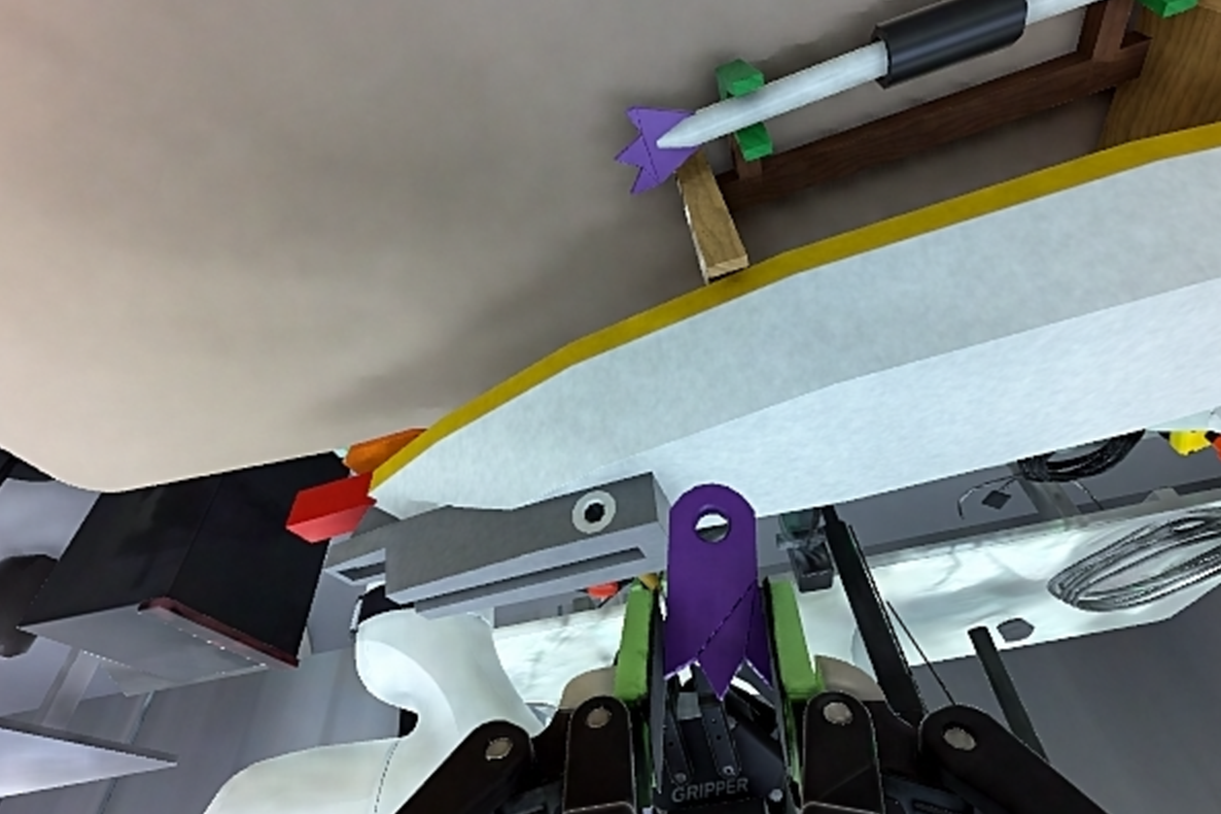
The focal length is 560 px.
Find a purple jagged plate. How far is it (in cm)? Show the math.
Pixel: (727, 586)
Edge pixels: (717, 484), (717, 696)
Apparent size = 696 - 484 = 212 px
Physical size: about 5.3 cm
Depth = focal length * physical size / apparent size = 560 * 5.3 / 212 = 14.0 cm
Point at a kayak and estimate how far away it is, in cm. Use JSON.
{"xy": [746, 376], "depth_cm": 21.9}
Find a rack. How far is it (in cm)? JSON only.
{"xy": [1217, 42], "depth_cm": 22.8}
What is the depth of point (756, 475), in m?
0.25
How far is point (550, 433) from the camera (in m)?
0.24
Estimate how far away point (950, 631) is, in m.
1.10
